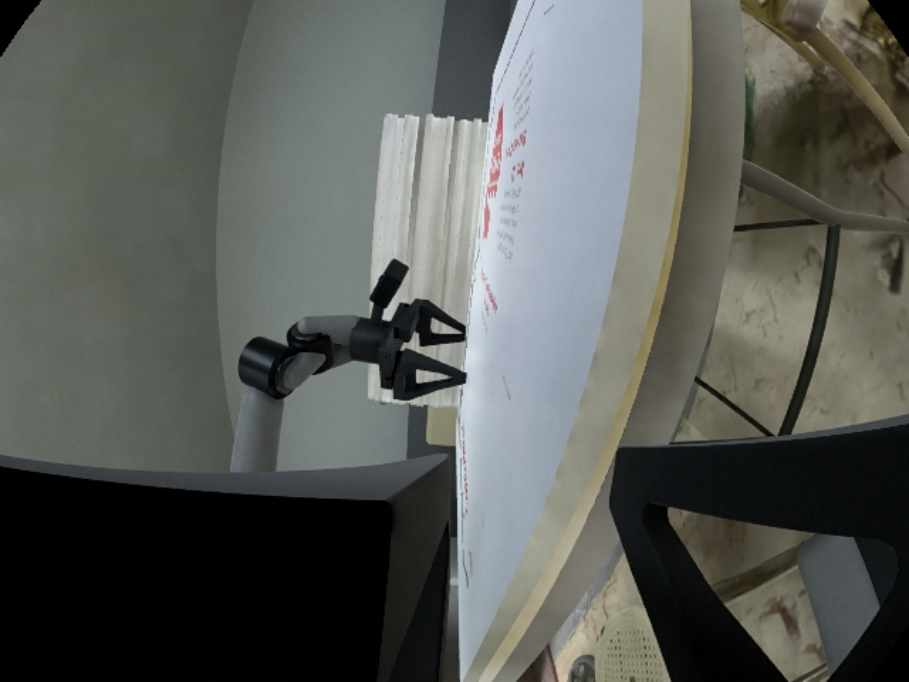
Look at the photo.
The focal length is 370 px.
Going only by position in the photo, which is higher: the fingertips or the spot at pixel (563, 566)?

the fingertips

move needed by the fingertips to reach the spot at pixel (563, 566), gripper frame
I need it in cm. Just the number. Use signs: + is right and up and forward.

2.5, -6.3, 4.3

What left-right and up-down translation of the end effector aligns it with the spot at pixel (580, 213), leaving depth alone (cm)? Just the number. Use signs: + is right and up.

1.5, 5.8

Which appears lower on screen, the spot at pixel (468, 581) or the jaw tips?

the spot at pixel (468, 581)

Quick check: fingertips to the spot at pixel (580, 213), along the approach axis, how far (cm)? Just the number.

2.1

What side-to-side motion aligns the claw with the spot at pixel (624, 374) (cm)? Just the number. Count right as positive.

2.1

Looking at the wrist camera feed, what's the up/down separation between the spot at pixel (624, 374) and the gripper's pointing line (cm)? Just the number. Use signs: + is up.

2.1

